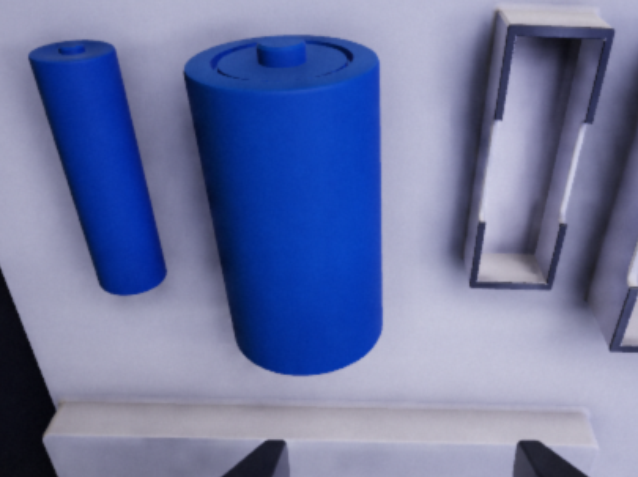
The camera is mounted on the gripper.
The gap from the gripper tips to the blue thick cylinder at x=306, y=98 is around 6.7 centimeters.
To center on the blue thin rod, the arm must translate left.
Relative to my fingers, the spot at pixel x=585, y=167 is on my right.
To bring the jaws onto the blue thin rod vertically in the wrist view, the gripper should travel 4.2 centimeters up.
